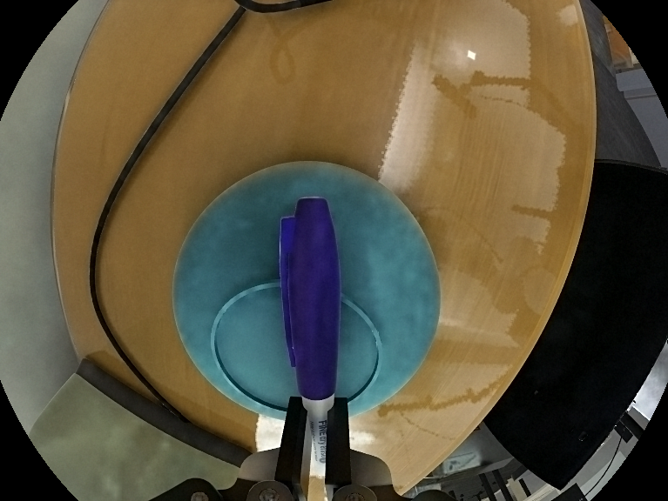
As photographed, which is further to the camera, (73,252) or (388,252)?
(73,252)

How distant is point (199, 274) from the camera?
9.1 cm

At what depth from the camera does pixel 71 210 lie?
0.139m

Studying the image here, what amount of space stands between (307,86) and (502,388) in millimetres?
334

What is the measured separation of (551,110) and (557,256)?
0.131m

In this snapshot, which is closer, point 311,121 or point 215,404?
point 311,121

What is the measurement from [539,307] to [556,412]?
0.767 ft

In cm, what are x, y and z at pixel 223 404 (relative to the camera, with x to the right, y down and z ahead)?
(-10.8, 15.1, 19.2)

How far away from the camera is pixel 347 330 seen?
93 millimetres

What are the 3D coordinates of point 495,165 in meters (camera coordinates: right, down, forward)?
(0.114, -0.060, 0.142)

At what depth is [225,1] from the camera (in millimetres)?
104

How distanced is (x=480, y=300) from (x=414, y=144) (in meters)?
0.127

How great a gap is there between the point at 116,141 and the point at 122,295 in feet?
0.432

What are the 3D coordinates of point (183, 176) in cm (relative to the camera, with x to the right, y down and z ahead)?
(-10.1, -5.0, 13.9)

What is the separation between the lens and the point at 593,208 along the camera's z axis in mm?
179

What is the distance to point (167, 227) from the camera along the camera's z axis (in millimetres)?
148

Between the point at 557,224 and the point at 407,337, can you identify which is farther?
the point at 557,224

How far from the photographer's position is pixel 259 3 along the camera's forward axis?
8.3 centimetres

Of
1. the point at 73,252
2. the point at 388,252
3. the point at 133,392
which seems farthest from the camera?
the point at 133,392

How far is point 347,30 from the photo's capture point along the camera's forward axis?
117 millimetres

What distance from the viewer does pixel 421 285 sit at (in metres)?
0.100

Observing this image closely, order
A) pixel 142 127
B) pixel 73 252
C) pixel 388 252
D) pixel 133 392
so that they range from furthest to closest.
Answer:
pixel 133 392
pixel 73 252
pixel 142 127
pixel 388 252

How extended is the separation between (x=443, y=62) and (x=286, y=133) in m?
0.120
